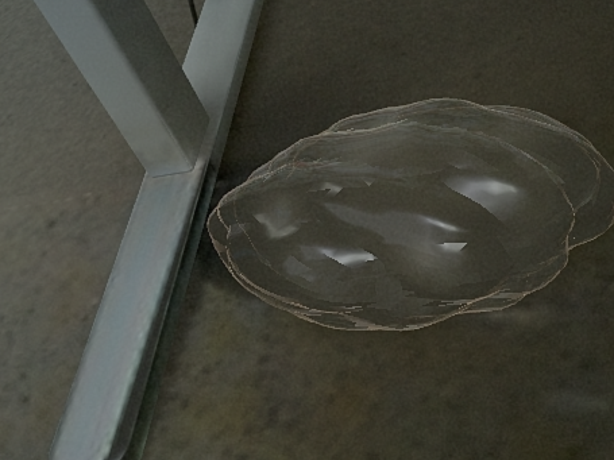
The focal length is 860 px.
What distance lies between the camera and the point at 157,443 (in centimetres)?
67.0

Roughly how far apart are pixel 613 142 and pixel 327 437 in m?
0.339

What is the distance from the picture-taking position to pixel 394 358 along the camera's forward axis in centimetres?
64.7

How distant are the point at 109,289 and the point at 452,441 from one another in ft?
1.100

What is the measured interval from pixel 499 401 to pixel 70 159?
23.49 inches

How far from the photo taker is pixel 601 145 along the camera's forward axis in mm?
719

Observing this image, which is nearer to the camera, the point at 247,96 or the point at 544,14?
the point at 544,14

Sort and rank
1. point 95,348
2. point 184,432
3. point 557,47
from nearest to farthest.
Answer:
1. point 184,432
2. point 95,348
3. point 557,47

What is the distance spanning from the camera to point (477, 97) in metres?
0.812

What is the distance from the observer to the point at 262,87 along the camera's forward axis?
37.35 inches

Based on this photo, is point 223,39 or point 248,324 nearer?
point 248,324

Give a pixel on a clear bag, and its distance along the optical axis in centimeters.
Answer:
[485,178], 61.3 centimeters

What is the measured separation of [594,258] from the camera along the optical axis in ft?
2.117

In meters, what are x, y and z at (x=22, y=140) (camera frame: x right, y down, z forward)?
(-0.350, -0.109, 1.052)

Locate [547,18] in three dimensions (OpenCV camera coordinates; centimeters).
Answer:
(23.7, -20.9, 85.6)

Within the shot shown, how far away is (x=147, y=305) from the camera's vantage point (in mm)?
725

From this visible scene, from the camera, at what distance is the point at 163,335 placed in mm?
706

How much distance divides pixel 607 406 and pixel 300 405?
0.218m
